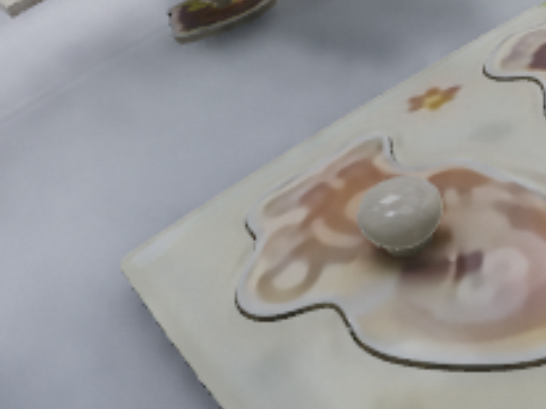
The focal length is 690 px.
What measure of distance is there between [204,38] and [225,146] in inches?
3.60

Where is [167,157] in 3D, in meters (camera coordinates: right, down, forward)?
(-0.028, -0.012, 0.181)

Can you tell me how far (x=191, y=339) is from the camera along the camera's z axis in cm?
10.9

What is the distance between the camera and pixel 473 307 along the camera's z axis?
92mm

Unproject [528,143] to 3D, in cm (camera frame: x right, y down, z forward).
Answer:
(4.6, -1.1, 11.9)

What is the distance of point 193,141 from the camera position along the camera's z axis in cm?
18.3

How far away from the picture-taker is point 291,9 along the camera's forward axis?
0.808 feet

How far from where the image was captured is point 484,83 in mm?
142

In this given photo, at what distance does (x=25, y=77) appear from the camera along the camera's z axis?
0.311m

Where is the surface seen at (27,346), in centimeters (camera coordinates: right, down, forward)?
(-5.1, 2.9, 13.6)

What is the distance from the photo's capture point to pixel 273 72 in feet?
0.662

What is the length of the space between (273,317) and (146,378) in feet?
0.087

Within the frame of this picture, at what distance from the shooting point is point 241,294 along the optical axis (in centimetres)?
11.3

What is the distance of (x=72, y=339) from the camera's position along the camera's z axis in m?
0.132
